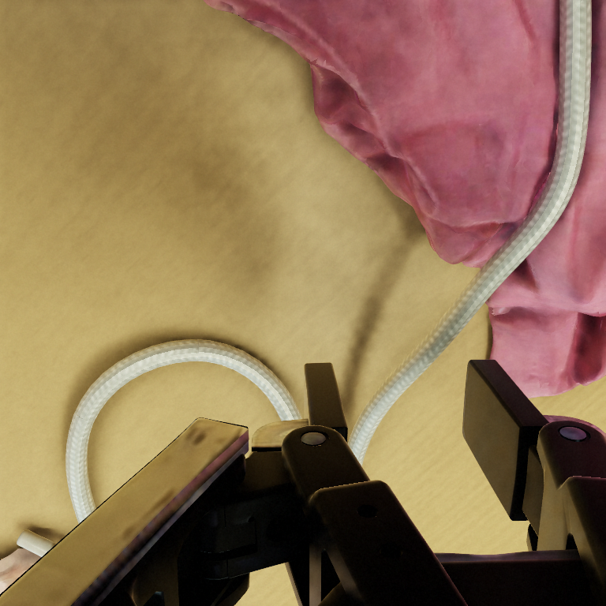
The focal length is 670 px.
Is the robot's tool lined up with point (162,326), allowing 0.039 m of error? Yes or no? no
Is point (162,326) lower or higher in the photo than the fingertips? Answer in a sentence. Point (162,326) is higher in the photo.
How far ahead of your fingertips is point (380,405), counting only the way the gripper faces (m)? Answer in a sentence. Moving straight along its axis, the tool tip reaches the level of point (380,405) after 0.024 m.
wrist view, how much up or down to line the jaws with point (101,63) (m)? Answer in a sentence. On the wrist cam picture, point (101,63) is away from where the fingers aim, vertically, by 0.081 m up.
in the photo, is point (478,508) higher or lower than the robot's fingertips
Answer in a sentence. In the photo, point (478,508) appears lower than the robot's fingertips.
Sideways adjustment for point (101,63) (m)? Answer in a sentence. Measured left/right from the fingertips, point (101,63) sits 0.073 m to the left.
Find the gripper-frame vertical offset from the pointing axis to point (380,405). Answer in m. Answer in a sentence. For the arm to point straight at point (380,405), its up/down shift in the gripper's frame is 0.014 m down.
